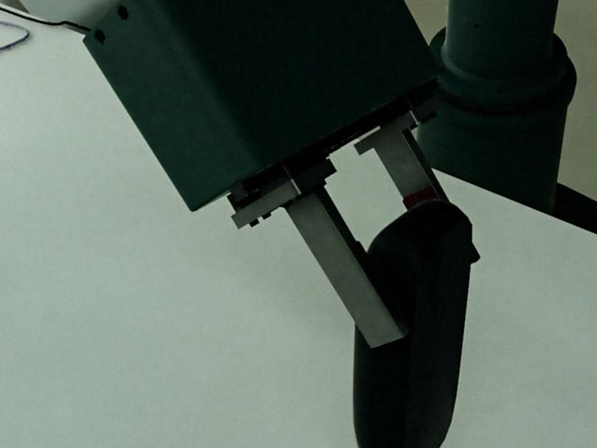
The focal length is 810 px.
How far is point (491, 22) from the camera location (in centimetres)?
70.5

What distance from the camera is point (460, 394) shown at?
0.48m

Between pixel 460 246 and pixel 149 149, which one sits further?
pixel 149 149

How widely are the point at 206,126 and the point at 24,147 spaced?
1.464 feet

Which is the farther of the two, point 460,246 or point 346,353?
point 346,353

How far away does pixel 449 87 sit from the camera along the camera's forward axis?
2.501 feet

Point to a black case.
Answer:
(434,300)

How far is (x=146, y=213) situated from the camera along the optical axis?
1.998 ft

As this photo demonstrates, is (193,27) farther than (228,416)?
No

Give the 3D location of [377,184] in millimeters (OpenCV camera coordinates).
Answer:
(60, -30, 607)

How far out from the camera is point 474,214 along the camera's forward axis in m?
0.58

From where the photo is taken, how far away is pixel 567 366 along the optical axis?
487 millimetres

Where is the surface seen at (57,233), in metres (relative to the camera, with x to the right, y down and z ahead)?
(-0.178, 0.007, 0.603)

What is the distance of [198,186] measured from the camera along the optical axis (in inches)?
11.31

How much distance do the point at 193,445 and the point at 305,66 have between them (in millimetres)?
261

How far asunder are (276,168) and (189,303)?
278 mm

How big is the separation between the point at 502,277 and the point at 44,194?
0.35 metres

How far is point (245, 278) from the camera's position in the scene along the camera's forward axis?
558 mm
